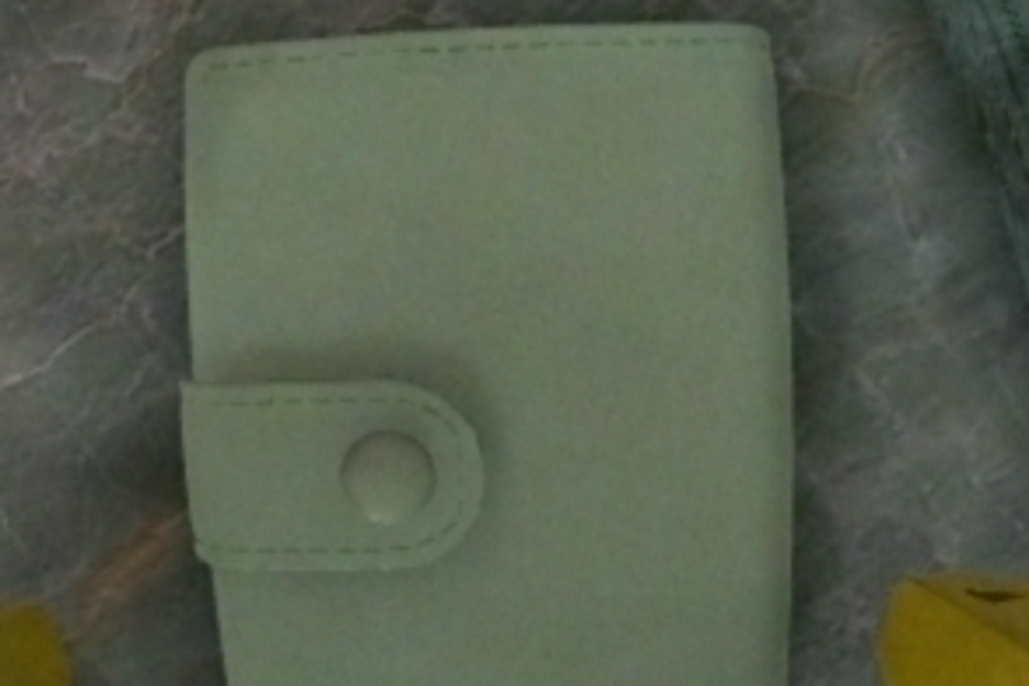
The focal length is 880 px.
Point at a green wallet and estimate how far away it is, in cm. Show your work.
Location: (425, 593)
Opposite edges: (182, 443), (790, 415)
Span in pixels = sqrt((790 - 182)^2 + (443 - 415)^2) = 609 px
Real span ≈ 7.3 cm
Distance from the camera = focal length * real span / span in pixels = 880 * 7.3 / 609 = 10.5 cm
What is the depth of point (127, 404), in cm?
11.3
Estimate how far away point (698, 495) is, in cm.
10.0
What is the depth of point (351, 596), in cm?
9.9
